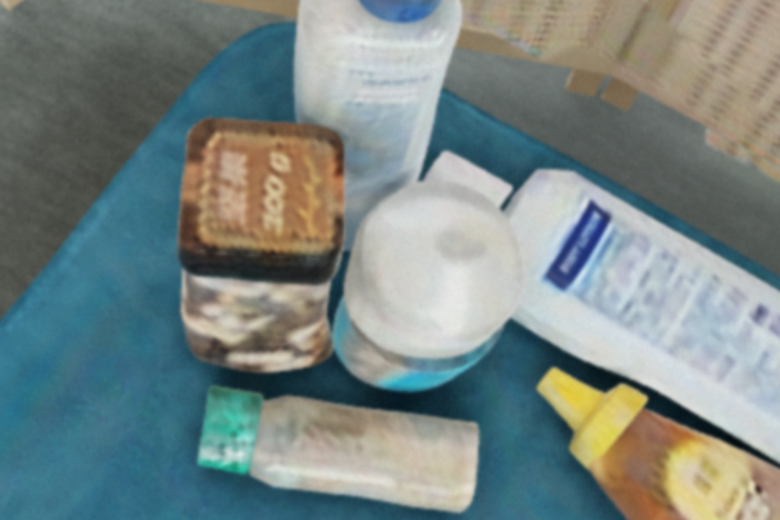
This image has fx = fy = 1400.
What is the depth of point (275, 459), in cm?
56.4
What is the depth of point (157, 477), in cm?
59.2
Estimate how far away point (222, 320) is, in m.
0.57
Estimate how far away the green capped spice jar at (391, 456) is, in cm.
56.8
